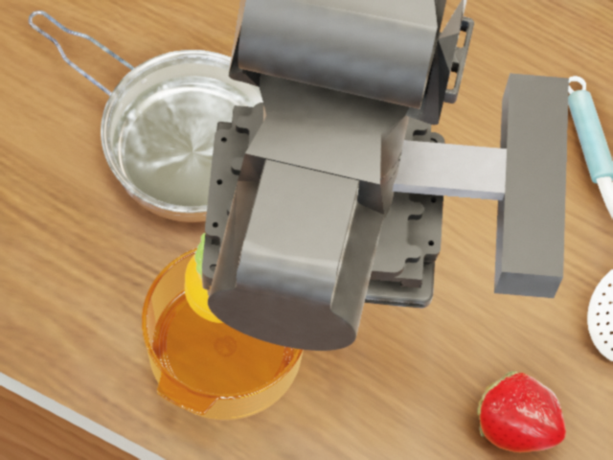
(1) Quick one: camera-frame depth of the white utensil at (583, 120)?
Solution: The camera is 107 cm from the white utensil at (583, 120).
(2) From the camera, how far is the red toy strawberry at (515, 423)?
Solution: Looks like 97 cm.
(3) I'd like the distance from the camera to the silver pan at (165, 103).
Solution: Somewhere near 108 cm.
